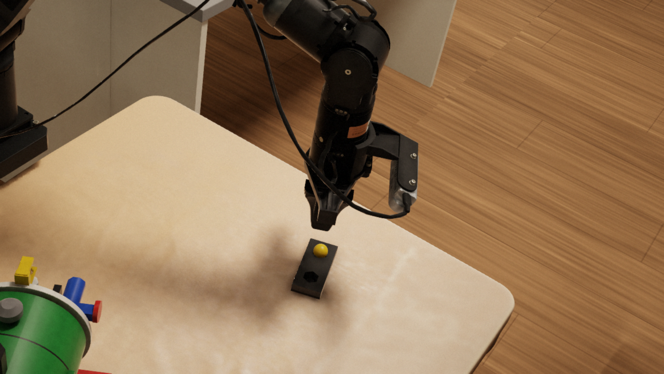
Input: Pixel <201, 312> or pixel <647, 146>, farther from camera? Reply in plain English.
Output: Pixel <647, 146>, by depth.
Input: Can you tell how much farther the camera is from pixel <594, 115> than from pixel <194, 161>? Round it. Reply in plain English.
Output: Around 65 in deeper.
Input: Measure the straight-line distance from pixel <521, 282> to the black rectangular block at pixel <314, 281>. Round it. Reply in plain English.
Output: Close to 49 in.
